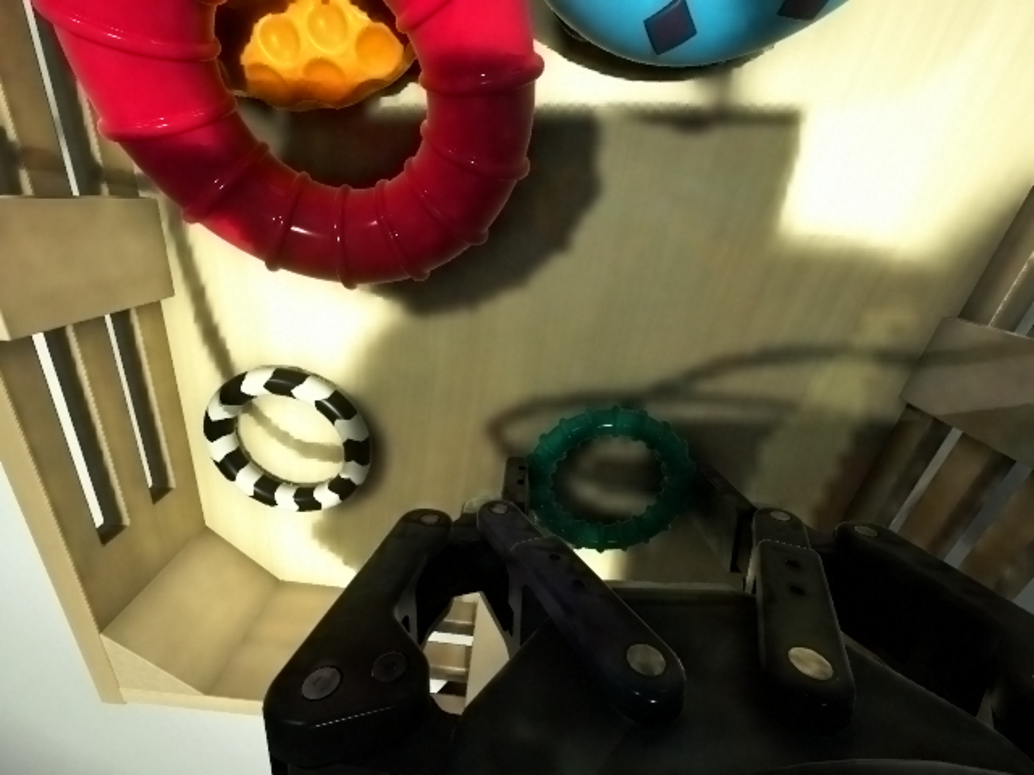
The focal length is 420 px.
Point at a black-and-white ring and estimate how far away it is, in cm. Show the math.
Location: (223, 423)
Edge pixels: (210, 400), (364, 477)
Apparent size = √((364 − 210)² + (477 − 400)²) = 172 px
True size ≈ 5.9 cm
Depth = focal length × true size ÷ apparent size = 420 × 5.9 ÷ 172 = 14.4 cm
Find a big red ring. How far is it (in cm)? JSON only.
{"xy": [459, 159], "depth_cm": 9.4}
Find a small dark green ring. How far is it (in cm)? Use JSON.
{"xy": [648, 431], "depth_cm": 14.5}
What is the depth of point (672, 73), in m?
0.114
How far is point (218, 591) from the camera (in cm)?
17.1
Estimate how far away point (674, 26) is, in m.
0.090
